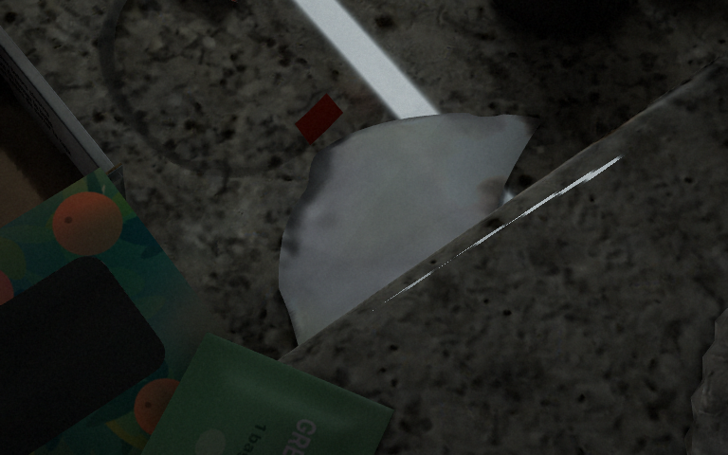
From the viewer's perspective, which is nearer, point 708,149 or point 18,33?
point 708,149

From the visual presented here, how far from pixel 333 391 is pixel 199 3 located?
0.932 ft

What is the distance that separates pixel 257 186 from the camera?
0.715 m

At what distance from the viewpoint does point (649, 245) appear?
22.46 inches

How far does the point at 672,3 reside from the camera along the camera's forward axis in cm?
75.9

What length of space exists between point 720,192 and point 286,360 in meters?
0.175

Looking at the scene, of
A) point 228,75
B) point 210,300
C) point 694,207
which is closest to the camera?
point 694,207

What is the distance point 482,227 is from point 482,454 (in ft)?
0.296

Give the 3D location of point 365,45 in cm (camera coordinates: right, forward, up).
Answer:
(0.1, 75.0, 8.9)

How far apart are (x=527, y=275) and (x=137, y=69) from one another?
26.3cm

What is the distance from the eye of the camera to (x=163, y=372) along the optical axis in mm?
575

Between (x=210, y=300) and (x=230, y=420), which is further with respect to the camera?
(x=210, y=300)

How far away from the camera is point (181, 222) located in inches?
27.85

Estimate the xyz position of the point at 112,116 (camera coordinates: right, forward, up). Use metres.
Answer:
(-0.119, 0.733, 0.053)

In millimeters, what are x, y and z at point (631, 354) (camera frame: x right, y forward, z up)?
(96, 551, -45)

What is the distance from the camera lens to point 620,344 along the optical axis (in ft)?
1.814

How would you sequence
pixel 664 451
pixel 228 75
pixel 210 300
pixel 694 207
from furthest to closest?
pixel 228 75 → pixel 210 300 → pixel 694 207 → pixel 664 451

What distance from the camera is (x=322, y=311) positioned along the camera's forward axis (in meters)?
0.674

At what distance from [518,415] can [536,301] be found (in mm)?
44

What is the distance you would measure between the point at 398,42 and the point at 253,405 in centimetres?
26.5

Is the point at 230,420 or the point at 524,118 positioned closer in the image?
the point at 230,420

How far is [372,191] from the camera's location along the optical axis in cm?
70.0

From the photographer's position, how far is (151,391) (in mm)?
571
